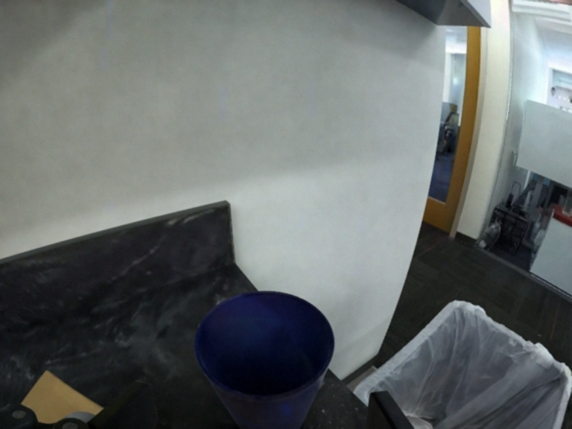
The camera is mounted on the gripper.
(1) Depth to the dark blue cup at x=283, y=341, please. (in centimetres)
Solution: ~19.7 cm
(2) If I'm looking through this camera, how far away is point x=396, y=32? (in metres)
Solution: ~0.430 m
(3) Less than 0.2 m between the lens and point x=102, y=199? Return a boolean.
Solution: false
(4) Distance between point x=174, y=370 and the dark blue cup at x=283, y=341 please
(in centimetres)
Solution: ~13.1 cm
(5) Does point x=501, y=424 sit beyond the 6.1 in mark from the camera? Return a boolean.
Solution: true
